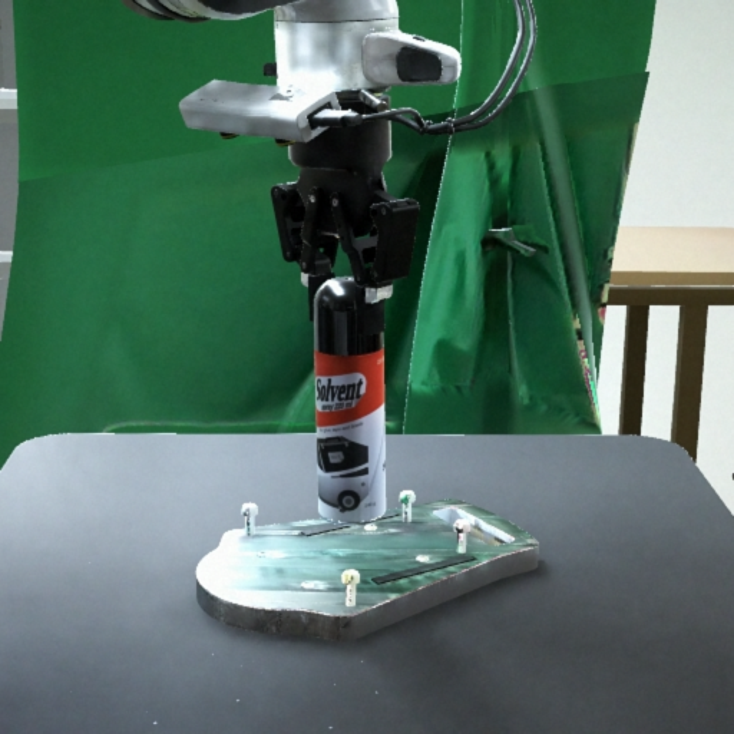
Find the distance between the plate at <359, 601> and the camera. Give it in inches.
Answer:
about 41.6 inches
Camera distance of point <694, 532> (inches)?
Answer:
about 49.2 inches
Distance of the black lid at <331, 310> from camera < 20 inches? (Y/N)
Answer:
N
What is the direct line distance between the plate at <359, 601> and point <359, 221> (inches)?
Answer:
about 11.0 inches
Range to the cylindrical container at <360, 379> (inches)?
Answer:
about 41.7 inches
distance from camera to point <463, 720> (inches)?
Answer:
about 36.7 inches
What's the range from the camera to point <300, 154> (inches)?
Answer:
about 39.8 inches
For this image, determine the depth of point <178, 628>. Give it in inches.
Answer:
about 41.6 inches
